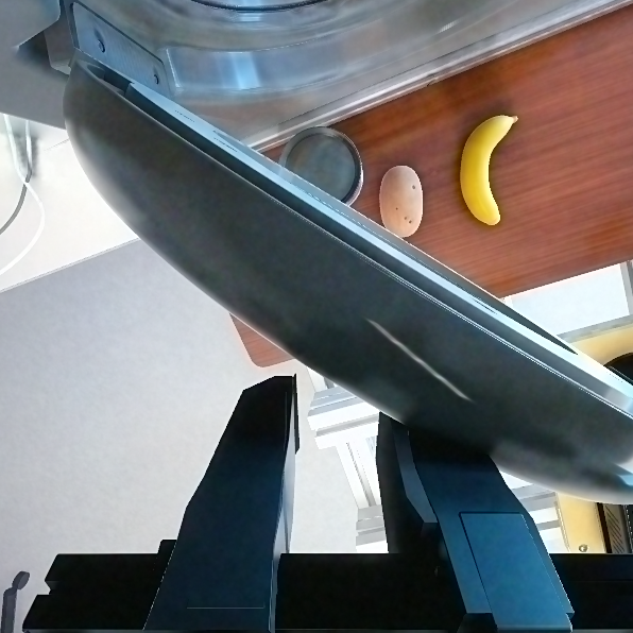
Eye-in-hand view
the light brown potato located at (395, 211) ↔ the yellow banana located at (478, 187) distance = 7.2 centimetres.
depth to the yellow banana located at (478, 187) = 35.3 centimetres.
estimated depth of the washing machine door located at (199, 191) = 7.0 centimetres.
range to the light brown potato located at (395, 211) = 35.5 centimetres.
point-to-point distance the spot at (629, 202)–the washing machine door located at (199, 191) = 42.6 centimetres.
